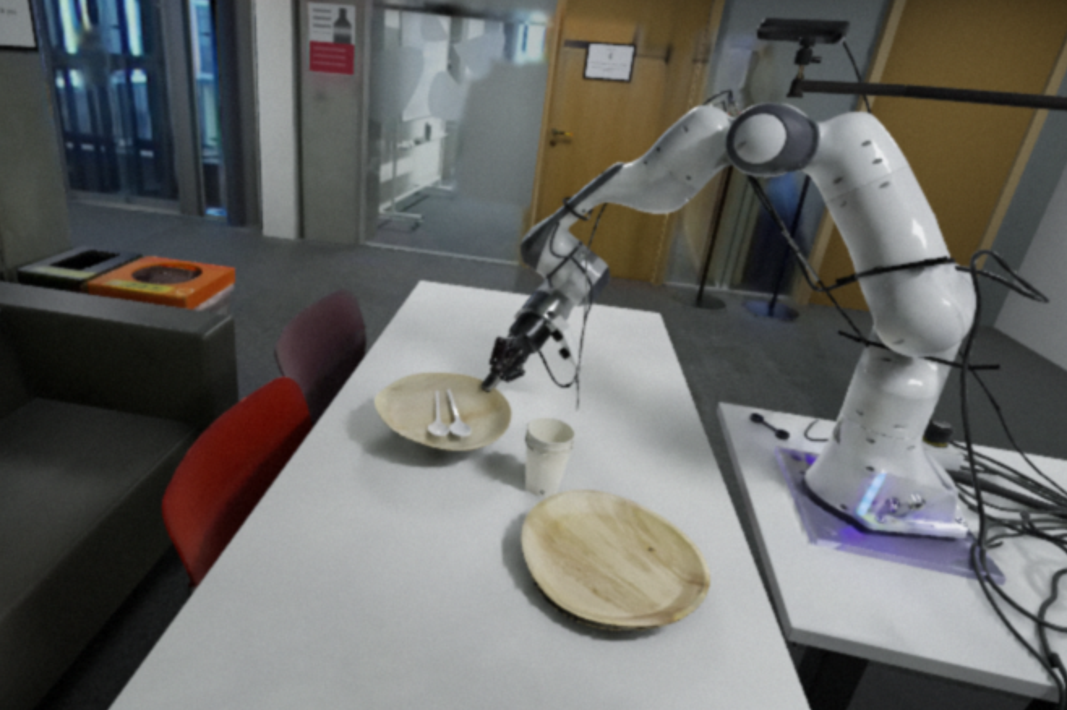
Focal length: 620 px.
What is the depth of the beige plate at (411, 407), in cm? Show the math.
Actual size ≈ 24.6 cm
Edge pixels: (376, 411), (510, 411)
Apparent size = 510 − 376 = 134 px
Distance = focal length × actual size / apparent size = 620 × 24.6 / 134 = 113.8 cm
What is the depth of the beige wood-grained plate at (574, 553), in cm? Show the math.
Actual size ≈ 25.1 cm
Edge pixels: (522, 530), (706, 592)
Apparent size = √((706 − 522)² + (592 − 530)²) = 194 px
Distance = focal length × actual size / apparent size = 620 × 25.1 / 194 = 80.2 cm
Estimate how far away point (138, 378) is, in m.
1.723
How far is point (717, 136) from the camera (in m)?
0.978
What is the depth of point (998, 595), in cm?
87.4
